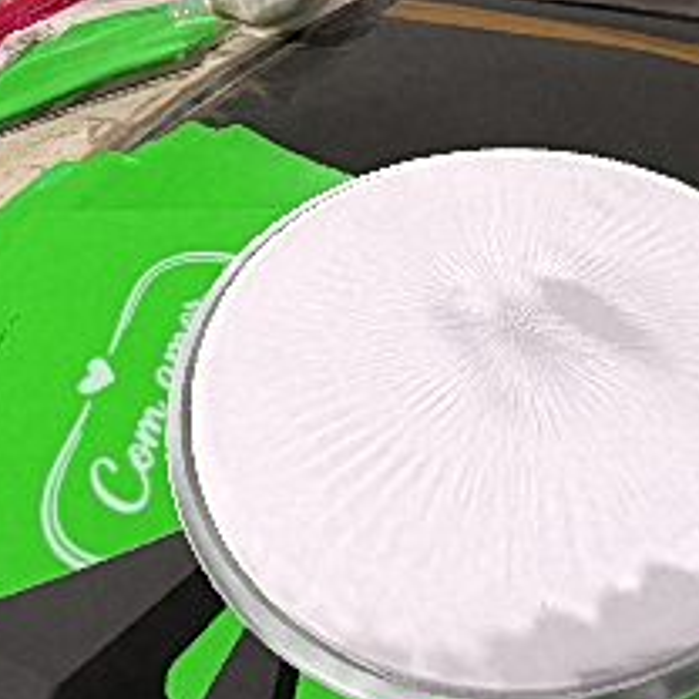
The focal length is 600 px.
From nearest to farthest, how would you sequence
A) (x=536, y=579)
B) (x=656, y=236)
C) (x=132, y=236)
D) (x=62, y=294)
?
(x=536, y=579), (x=656, y=236), (x=62, y=294), (x=132, y=236)

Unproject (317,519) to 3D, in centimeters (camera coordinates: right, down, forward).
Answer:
(-0.3, 1.5, 5.1)

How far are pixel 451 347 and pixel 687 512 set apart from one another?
0.028 m

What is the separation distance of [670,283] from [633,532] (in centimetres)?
3.0

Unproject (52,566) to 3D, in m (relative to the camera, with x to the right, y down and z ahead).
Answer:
(-0.133, 0.098, 0.235)

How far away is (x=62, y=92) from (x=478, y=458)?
63.9 cm

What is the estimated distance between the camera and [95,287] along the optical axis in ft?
1.128

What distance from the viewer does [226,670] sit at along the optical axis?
0.099 meters

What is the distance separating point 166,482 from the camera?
10.06 inches

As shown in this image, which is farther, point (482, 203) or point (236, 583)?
point (482, 203)

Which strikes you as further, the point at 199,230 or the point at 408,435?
the point at 199,230

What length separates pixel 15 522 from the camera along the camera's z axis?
249 millimetres

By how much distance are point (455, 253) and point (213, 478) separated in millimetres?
37

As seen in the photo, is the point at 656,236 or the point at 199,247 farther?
the point at 199,247

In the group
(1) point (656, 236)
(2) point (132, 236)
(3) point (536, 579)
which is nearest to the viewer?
(3) point (536, 579)

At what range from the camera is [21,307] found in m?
0.340

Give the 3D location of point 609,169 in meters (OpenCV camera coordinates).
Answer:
(0.036, -0.025, 0.075)

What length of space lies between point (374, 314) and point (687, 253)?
0.037 meters

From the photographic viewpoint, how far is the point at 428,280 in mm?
67

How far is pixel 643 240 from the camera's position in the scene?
65 mm

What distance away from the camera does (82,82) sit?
54.4 centimetres

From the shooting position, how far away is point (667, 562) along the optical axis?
4.2 centimetres
